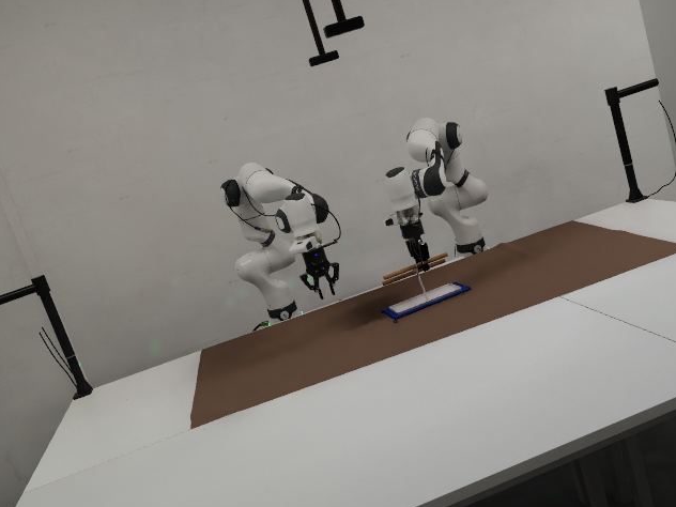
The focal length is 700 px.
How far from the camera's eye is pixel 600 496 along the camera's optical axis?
2.16 metres

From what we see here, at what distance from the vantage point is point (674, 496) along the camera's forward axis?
7.218 feet

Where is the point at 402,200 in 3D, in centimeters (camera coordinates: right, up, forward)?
(21.4, 17.5, 231.2)

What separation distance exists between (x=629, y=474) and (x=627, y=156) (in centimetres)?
131.5

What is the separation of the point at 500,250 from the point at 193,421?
139.7 cm

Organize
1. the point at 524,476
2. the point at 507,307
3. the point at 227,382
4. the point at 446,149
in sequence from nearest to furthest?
the point at 524,476
the point at 507,307
the point at 227,382
the point at 446,149

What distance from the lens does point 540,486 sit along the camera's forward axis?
2482 millimetres

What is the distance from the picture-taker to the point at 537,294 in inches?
84.45

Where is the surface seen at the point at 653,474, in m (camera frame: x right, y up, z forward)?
(1.065, -0.747, 2.342)

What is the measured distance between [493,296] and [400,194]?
0.45m

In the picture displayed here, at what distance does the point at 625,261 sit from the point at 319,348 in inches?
40.00

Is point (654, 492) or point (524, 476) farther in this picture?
point (654, 492)

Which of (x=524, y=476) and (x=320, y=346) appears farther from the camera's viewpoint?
(x=320, y=346)

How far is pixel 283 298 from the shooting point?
284.1 centimetres

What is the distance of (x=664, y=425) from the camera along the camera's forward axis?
2598mm

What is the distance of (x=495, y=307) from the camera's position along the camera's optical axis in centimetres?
215.2

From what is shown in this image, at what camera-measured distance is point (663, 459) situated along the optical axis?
240.1cm
